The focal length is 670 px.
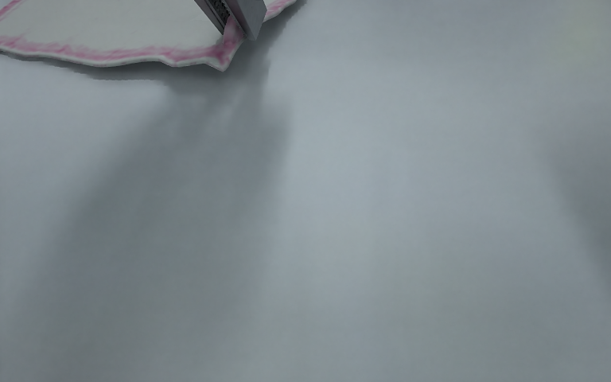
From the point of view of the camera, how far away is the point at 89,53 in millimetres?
448

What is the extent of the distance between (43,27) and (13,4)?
5.3cm

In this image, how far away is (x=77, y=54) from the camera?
1.478 feet

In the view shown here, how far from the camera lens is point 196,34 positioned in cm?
44.1

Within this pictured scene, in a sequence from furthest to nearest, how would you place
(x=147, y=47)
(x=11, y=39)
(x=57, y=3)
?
(x=57, y=3) > (x=11, y=39) > (x=147, y=47)

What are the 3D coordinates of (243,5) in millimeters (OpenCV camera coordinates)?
(-36, -109, 390)

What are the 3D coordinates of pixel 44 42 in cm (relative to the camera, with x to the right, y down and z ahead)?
(-18.3, -10.4, 46.9)

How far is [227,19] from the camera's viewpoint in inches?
16.31

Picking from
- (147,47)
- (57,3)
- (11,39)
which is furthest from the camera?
(57,3)

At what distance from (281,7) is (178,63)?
0.314ft

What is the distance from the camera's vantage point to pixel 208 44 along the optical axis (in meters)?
0.425

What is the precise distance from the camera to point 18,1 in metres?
0.520

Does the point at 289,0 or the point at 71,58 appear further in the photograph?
the point at 289,0

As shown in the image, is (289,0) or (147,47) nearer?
(147,47)

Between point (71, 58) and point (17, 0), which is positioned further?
point (17, 0)

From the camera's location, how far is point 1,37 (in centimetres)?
48.0

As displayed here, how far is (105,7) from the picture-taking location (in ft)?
1.642

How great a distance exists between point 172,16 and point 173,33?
31 mm

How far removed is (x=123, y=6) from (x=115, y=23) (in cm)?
2.7

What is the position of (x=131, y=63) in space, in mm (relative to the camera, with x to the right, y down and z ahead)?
(-113, -83, 434)

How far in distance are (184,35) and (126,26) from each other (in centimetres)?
5.5

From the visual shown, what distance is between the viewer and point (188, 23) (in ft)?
1.499

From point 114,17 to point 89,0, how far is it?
44 millimetres
